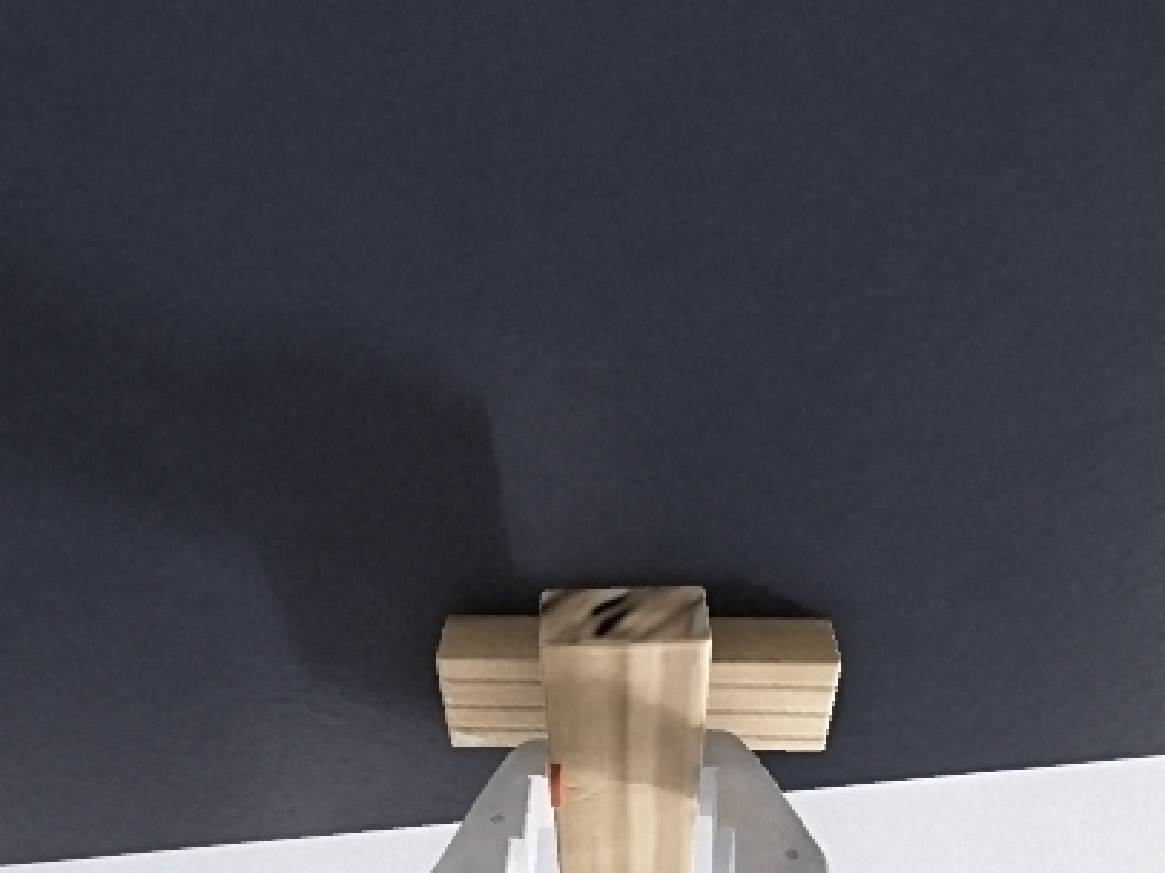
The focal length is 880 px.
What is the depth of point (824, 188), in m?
0.105
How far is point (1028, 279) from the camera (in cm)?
11.2
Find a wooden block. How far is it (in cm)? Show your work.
Location: (638, 811)
Endpoints: (548, 749), (703, 749)
Size in the image = 703 - 548 = 155 px
Actual size ≈ 2.1 cm
Distance = focal length * actual size / size in the image = 880 * 2.1 / 155 = 11.9 cm
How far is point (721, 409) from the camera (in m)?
0.123
